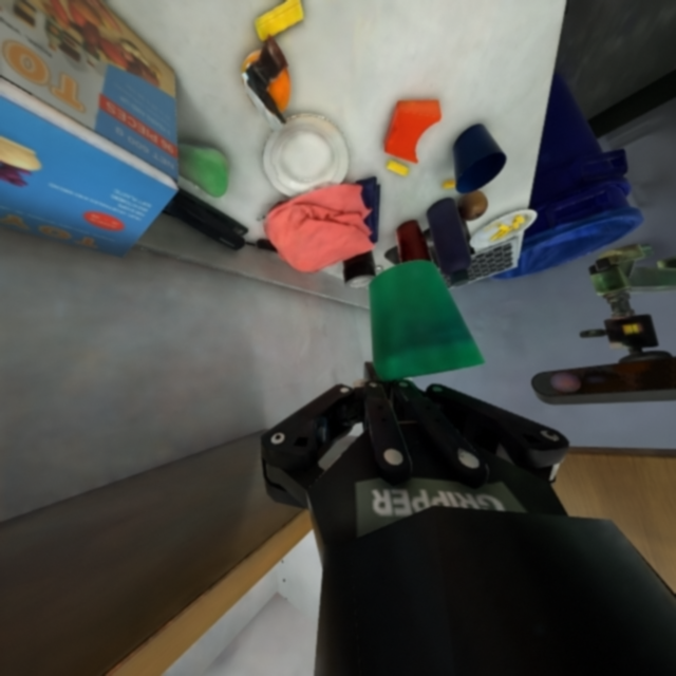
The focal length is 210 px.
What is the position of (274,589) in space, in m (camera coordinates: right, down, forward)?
(-0.131, 0.516, 0.421)

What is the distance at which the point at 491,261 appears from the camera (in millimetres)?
924

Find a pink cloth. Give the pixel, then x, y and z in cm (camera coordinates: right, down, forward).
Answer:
[341, 213], at (0.9, -29.1, 48.3)

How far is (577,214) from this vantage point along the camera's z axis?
2.819 feet

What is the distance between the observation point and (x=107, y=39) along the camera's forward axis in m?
0.198

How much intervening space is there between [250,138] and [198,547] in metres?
0.512

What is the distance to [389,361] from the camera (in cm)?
13.8

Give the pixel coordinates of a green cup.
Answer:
(430, 333)

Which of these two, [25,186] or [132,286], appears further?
[132,286]

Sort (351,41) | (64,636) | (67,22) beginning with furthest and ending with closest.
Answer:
(351,41)
(67,22)
(64,636)

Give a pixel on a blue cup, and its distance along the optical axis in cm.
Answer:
(473, 173), 41.4 cm

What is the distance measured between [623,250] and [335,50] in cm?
40.1

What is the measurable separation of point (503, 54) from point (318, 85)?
26.0 cm

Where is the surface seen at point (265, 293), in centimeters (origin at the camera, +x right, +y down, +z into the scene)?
(-20.8, -12.9, 59.2)

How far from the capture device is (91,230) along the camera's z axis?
0.857ft

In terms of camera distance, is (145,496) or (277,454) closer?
(277,454)

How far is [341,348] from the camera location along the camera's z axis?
2.654 ft

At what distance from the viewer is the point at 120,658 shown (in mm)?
90

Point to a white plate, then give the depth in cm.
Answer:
(316,157), 37.6 cm

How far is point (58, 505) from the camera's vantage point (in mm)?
255

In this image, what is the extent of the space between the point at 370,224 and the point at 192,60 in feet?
1.339
